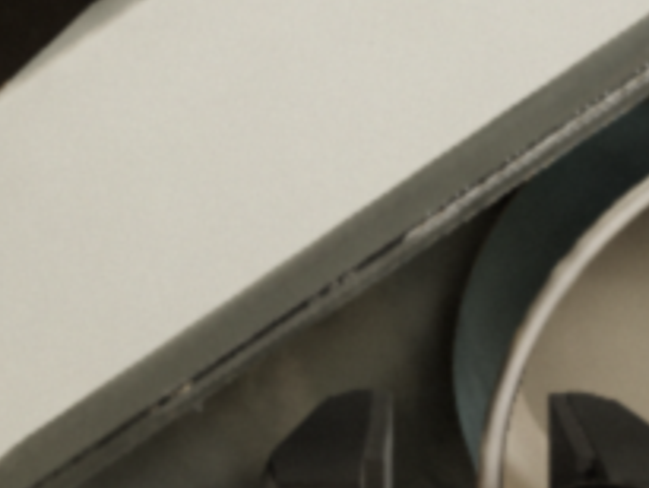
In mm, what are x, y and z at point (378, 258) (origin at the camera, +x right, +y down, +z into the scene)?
(8, 2, 140)

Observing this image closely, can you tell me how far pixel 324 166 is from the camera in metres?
0.141

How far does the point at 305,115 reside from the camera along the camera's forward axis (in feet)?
0.454

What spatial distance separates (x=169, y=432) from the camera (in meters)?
0.208

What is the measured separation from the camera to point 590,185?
174 mm

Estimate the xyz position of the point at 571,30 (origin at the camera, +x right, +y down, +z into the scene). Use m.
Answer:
(0.035, -0.030, 0.138)

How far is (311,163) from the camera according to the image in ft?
0.462

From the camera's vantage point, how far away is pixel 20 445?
14.9cm

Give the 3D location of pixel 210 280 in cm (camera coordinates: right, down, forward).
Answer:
(-1.5, 0.5, 14.5)

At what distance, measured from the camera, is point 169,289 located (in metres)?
0.145

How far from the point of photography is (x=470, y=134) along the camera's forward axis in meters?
0.142

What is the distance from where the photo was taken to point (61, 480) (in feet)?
0.480
